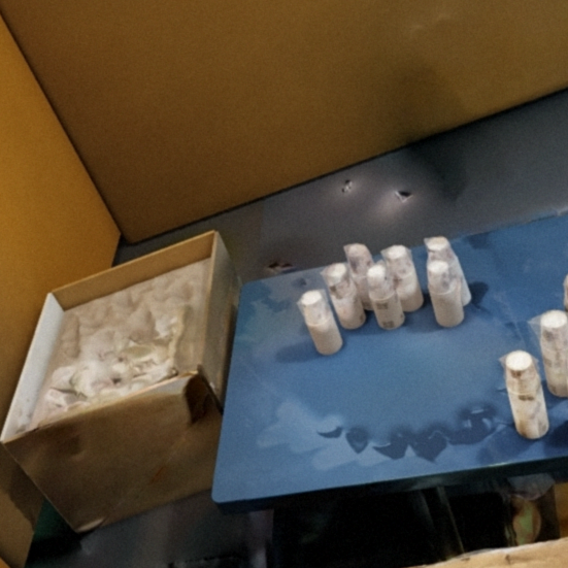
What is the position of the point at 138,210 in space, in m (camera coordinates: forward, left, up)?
(2.693, 0.455, 0.229)

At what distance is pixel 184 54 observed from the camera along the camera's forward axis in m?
2.389

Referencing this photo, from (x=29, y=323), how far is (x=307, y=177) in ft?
3.359

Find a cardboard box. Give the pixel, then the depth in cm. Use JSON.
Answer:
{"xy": [140, 371], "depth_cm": 186.9}

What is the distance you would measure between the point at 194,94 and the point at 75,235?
52.9 centimetres

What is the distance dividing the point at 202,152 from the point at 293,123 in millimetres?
288

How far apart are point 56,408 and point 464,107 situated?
5.078 feet

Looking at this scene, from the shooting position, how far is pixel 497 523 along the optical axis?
2.391 metres

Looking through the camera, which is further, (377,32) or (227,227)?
(227,227)

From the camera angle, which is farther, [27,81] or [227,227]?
[227,227]

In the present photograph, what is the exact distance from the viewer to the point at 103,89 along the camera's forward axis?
2.413m

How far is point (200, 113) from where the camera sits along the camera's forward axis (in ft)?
8.256

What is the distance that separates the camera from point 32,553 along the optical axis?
2034 millimetres

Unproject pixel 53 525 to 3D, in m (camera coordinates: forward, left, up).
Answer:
(2.074, 0.548, -0.572)

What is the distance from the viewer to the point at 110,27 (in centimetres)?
230.3

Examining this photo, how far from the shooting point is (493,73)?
2601 mm

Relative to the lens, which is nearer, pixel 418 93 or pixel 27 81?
pixel 27 81

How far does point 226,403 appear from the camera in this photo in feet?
5.859
